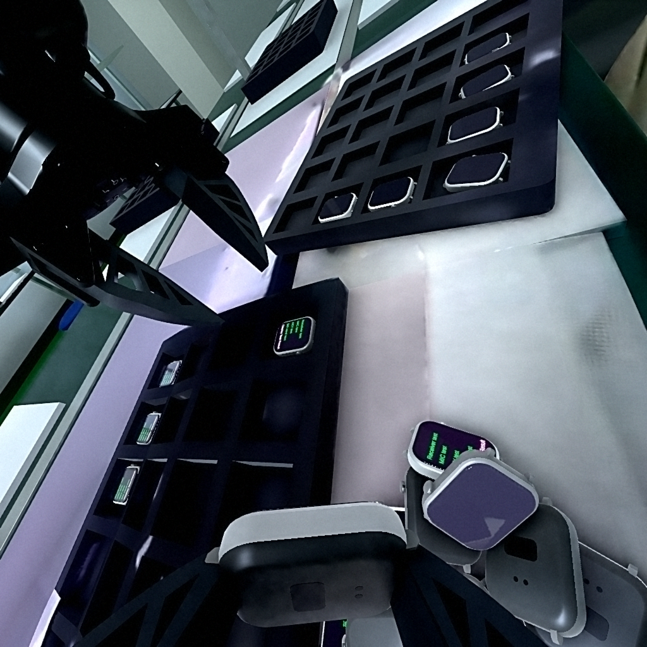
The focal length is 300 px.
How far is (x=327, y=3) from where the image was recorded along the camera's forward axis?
1015mm

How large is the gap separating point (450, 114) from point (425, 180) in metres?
0.099

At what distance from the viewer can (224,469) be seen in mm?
230

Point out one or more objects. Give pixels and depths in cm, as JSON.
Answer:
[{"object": "watch", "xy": [474, 478], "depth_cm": 13.0}]

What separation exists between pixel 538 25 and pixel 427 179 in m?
0.217

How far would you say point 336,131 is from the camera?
44.6 centimetres

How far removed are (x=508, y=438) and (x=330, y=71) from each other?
0.944 metres

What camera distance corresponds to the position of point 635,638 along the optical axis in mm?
110

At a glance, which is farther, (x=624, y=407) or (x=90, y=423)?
(x=90, y=423)

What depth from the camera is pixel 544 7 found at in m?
0.319

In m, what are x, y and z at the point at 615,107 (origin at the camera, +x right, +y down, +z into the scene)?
(0.258, -0.191, 0.262)

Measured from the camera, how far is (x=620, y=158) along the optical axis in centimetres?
23.6

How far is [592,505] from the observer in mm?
141

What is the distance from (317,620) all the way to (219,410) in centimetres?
25.0

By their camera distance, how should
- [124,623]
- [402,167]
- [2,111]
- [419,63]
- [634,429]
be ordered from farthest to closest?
[419,63] → [402,167] → [634,429] → [2,111] → [124,623]

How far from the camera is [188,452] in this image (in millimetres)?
264

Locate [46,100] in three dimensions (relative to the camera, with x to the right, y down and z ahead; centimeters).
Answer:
(-11.7, -9.4, 12.5)

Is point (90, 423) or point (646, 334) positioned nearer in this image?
point (646, 334)
